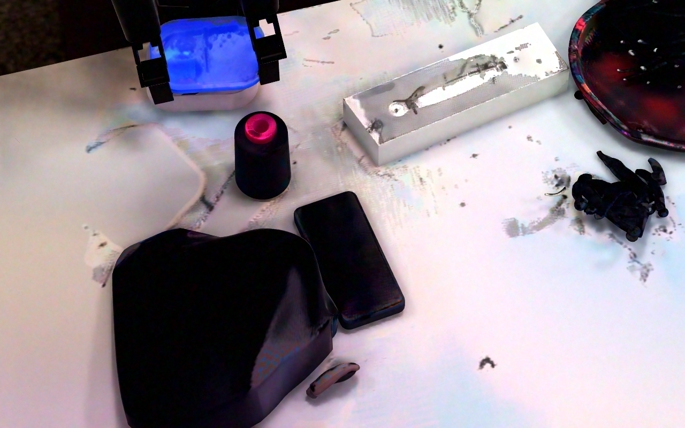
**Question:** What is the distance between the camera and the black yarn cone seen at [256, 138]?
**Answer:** 277 centimetres

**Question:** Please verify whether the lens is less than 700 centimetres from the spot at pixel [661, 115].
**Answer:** yes

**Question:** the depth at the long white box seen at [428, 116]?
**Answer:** 285 centimetres

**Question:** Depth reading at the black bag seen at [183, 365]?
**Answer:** 266 centimetres

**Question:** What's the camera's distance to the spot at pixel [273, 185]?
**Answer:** 282 centimetres

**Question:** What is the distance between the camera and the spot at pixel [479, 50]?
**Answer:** 290 centimetres

